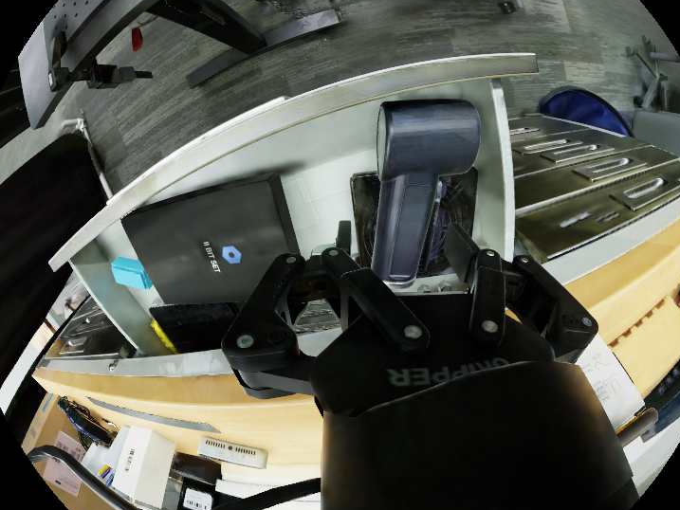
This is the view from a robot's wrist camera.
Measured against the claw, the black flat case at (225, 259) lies left.
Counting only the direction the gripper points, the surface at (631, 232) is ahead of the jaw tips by 0.012 metres.
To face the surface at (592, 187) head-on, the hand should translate 0.319 metres right and 0.022 metres up.
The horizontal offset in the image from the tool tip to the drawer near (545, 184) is 0.256 metres right.
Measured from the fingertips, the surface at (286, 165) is 0.129 metres away.
